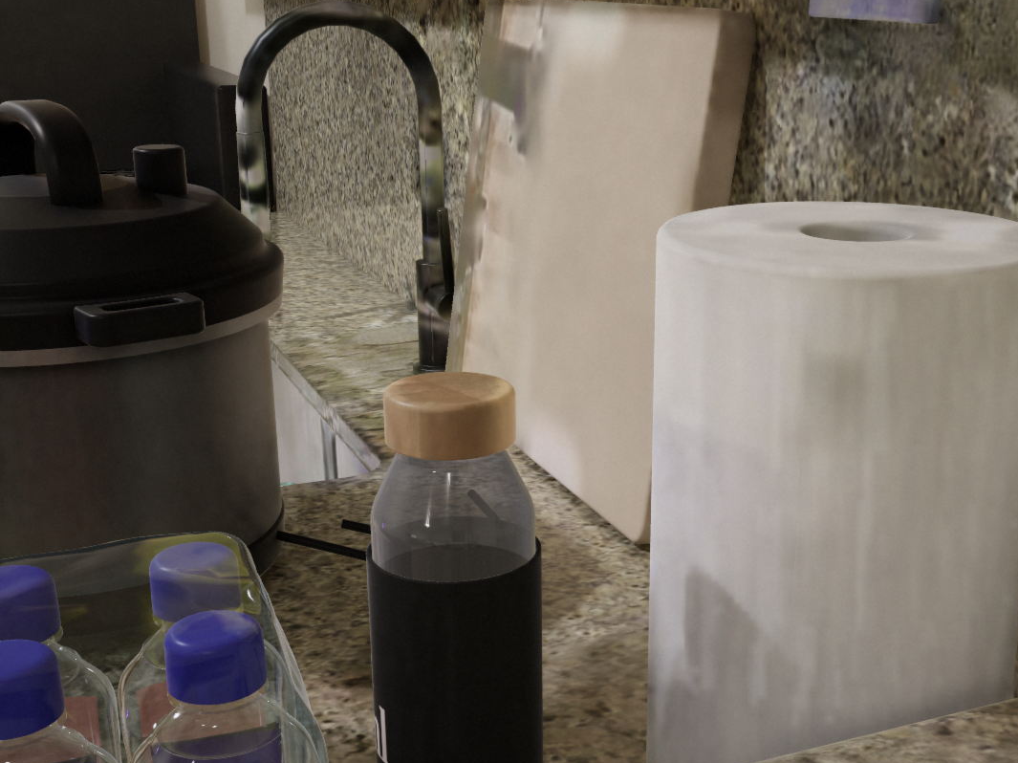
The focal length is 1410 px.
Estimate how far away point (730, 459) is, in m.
0.533
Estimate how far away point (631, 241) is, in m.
0.981
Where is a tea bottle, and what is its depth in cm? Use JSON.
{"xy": [448, 730], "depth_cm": 54.6}
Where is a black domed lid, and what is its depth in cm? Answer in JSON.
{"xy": [141, 257], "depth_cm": 78.1}
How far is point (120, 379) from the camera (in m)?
0.784
